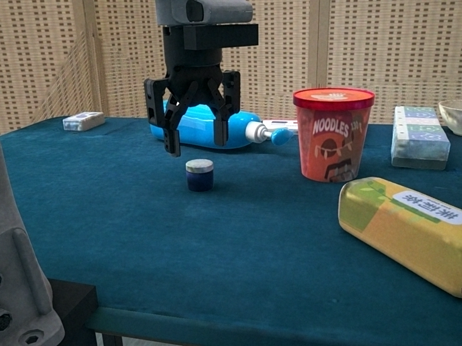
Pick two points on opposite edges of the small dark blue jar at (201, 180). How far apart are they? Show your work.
Actual span ≈ 3.8 cm
Edges: (187, 181), (213, 180)
Apparent span = √((213 - 187)² + (181 - 180)²) = 26 px
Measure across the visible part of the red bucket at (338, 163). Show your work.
Actual span ≈ 9.3 cm
Edges: (299, 144), (363, 144)
Apparent span = 363 - 299 = 64 px
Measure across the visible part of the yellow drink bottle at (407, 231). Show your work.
Actual span ≈ 7.1 cm
Edges: (392, 259), (429, 196)
Apparent span = √((429 - 392)² + (259 - 196)²) = 73 px
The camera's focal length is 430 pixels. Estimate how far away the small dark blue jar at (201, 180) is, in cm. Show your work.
Distance = focal length · actual span / apparent span = 430 · 3.8 / 26 = 62.8 cm
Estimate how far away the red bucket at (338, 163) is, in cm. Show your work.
Distance = focal length · actual span / apparent span = 430 · 9.3 / 64 = 62.5 cm
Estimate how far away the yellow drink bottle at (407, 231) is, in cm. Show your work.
Distance = focal length · actual span / apparent span = 430 · 7.1 / 73 = 41.8 cm
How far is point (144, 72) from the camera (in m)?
1.56
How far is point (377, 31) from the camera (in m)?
1.43
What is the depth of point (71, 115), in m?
1.44
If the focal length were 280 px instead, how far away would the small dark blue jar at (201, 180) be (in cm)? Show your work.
Distance = focal length · actual span / apparent span = 280 · 3.8 / 26 = 40.9 cm
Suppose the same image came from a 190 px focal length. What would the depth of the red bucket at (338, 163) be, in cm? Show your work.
Distance = focal length · actual span / apparent span = 190 · 9.3 / 64 = 27.6 cm
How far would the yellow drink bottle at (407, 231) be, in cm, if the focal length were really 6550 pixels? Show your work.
Distance = focal length · actual span / apparent span = 6550 · 7.1 / 73 = 637.1 cm
